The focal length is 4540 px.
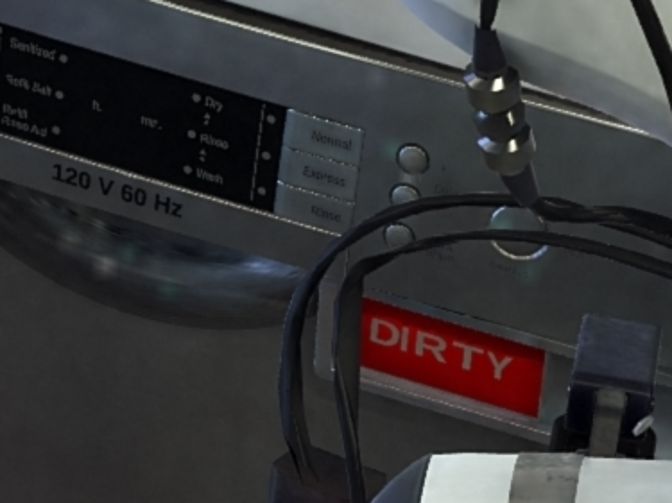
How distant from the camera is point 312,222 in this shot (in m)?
1.630

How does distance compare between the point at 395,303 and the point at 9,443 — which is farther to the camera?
the point at 9,443

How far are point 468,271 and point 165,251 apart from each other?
13.8cm

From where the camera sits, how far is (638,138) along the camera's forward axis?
5.160 ft

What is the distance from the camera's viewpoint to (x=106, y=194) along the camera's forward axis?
165.6 centimetres

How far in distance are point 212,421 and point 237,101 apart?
0.165m

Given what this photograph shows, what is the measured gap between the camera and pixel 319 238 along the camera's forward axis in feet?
5.358

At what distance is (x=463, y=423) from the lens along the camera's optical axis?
1686 millimetres

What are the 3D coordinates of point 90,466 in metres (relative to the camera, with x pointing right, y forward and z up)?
(-0.096, 1.770, -0.084)

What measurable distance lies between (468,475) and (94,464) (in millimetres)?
493

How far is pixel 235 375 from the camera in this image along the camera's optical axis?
171.2cm

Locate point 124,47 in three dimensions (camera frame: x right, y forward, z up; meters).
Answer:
(-0.075, 1.622, 0.073)

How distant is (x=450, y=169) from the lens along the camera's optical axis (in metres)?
1.600

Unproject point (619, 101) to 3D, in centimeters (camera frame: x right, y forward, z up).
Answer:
(7.6, 121.5, 4.0)

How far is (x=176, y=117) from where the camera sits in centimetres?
163.0

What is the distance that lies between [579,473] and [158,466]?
19.10 inches

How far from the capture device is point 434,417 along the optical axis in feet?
5.542

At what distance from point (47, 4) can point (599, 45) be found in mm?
459

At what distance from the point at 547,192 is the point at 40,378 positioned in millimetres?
255
